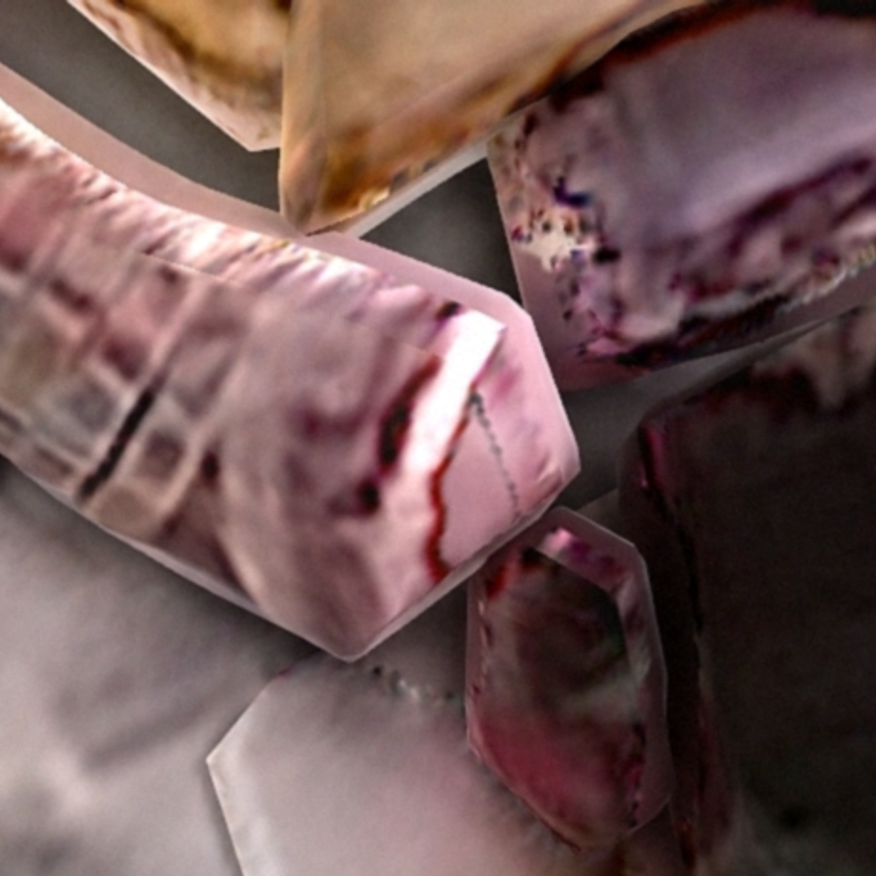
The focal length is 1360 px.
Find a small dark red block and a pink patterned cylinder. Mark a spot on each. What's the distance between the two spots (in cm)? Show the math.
Small dark red block: at (576, 642), depth ≈ 20.5 cm
Pink patterned cylinder: at (432, 445), depth ≈ 19.9 cm
Gap across the image ≈ 3.6 cm
Depth gap = 20.5 − 19.9 = 0.6 cm
Straight-line distance = √(gap across the image² + depth gap²) = √(3.6² + 0.6²) = 3.6 cm
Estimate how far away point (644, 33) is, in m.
0.254
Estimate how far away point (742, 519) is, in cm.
21.5
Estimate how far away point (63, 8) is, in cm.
26.1
